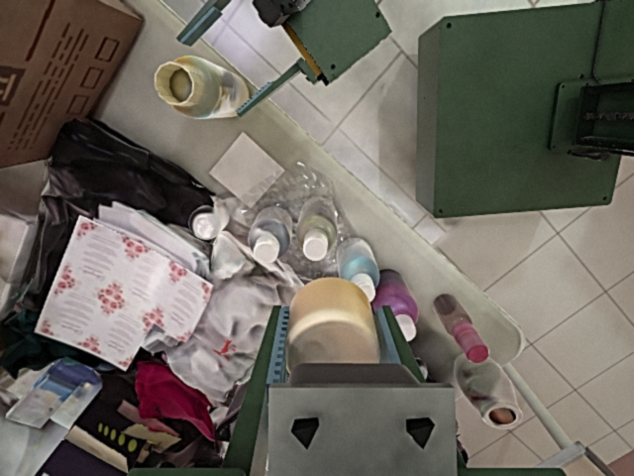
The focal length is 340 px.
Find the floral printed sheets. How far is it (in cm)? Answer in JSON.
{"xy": [161, 280], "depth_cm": 48.3}
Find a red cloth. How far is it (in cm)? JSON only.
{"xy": [168, 385], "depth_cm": 57.3}
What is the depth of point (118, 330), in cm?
50.9
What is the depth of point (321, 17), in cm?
30.3
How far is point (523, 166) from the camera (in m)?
0.939
